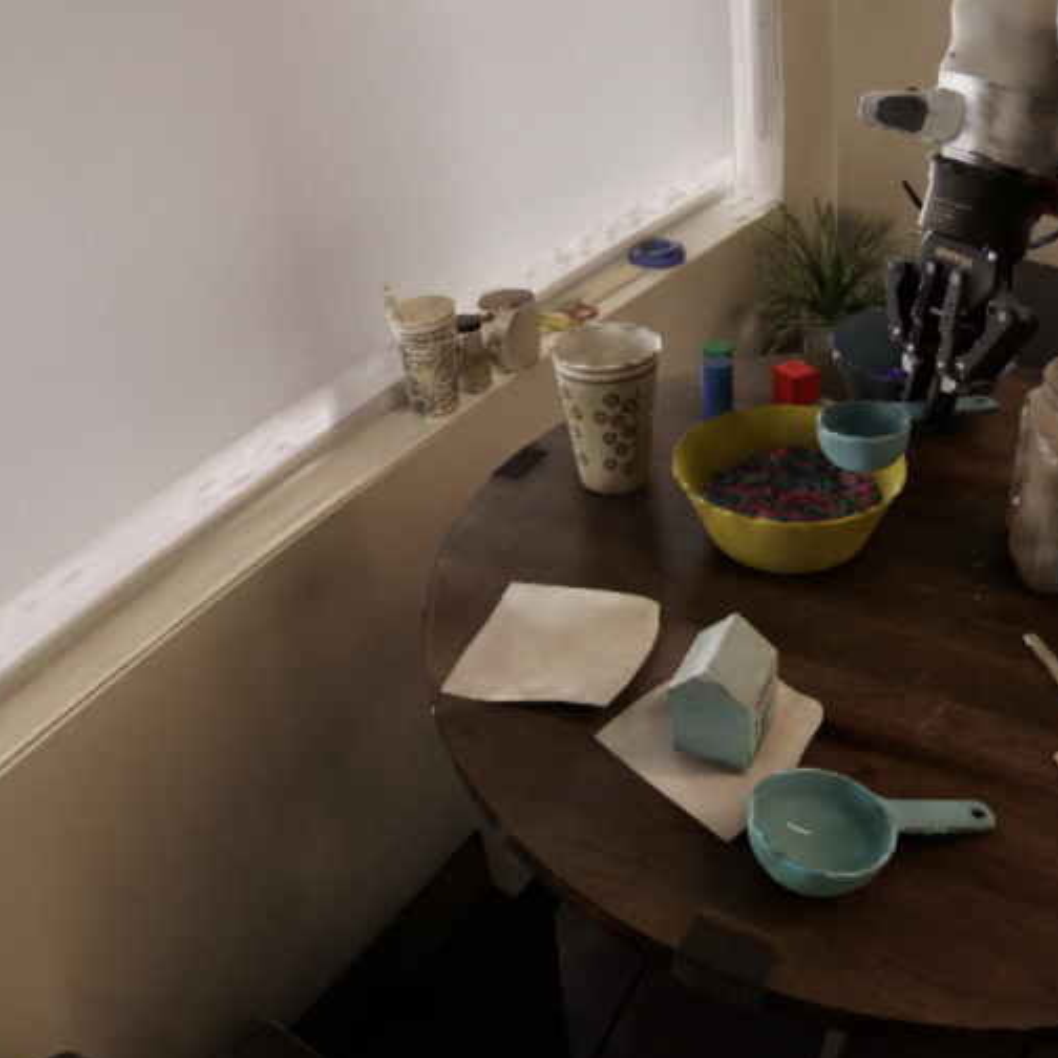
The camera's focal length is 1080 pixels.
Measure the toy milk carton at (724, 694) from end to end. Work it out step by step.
Real span ~ 8.5 cm
Endpoints: (697, 755), (754, 629)
Apparent span = sqrt((754 - 697)**2 + (755 - 629)**2) = 138 px
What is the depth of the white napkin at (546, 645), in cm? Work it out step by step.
Real span ~ 12.4 cm
Endpoints: (474, 639), (646, 654)
Apparent span = sqrt((646 - 474)**2 + (654 - 639)**2) = 173 px
Distance = focal length * real span / apparent span = 1080 * 12.4 / 173 = 77.4 cm
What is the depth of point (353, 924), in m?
1.61
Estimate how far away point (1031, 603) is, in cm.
72.1
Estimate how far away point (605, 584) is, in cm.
79.4
